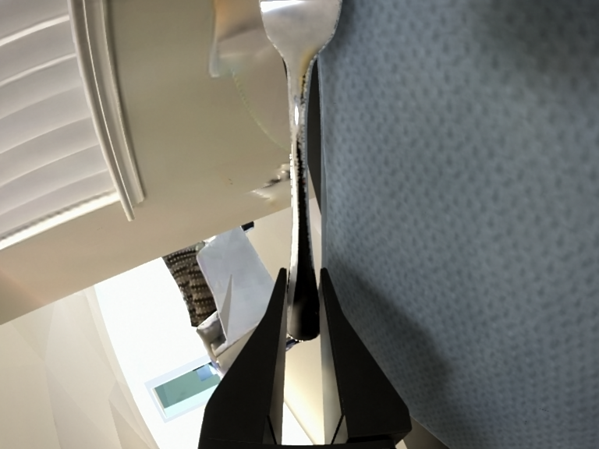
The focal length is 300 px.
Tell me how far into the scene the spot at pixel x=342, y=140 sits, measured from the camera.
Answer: 4.4 inches
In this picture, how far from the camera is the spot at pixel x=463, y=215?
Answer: 3.1 inches
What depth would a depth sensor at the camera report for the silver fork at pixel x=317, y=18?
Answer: 2.9 inches
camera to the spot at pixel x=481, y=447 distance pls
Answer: 3.6 inches
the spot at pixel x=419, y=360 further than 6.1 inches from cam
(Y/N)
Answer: N
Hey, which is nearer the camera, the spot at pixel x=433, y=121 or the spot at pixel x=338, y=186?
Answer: the spot at pixel x=433, y=121
